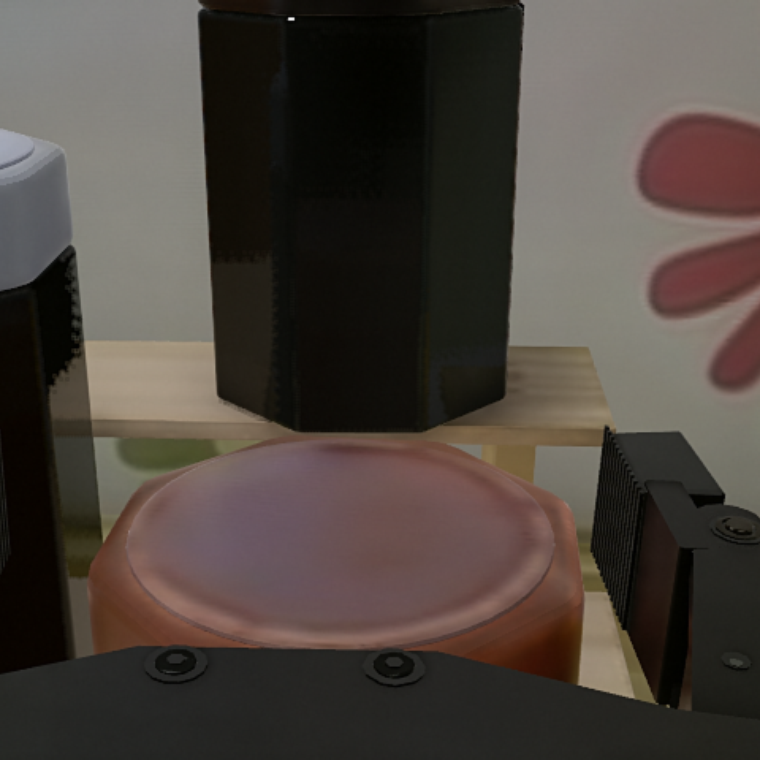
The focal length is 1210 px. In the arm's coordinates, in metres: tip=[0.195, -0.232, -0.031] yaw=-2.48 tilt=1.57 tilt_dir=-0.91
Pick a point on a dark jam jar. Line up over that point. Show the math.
Dark jam jar: pixel (421, 127)
Spot straight below the gripper: (304, 624)
Error right in the image ≈ 0.022 m
Error up in the image ≈ 0.116 m
Image right, in the arm's axes = (cos(yaw), sin(yaw)) = (cos(-2.48), sin(-2.48)) = (-0.789, -0.614)
Image up, in the arm's axes = (-sin(yaw), cos(yaw)) = (0.614, -0.789)
Move = error right × image right + error up × image up = 0.022 × (-0.789, -0.614) + 0.116 × (0.614, -0.789) = (0.054, -0.105) m
Goal = tip + move = (0.195, -0.232) + (0.054, -0.105) = (0.249, -0.337) m
Length of the move = √(0.054² + (-0.105)²) = 0.118 m
Lined up to begin with (within 0.02 m)? 0.118 ≥ 0.02, so no
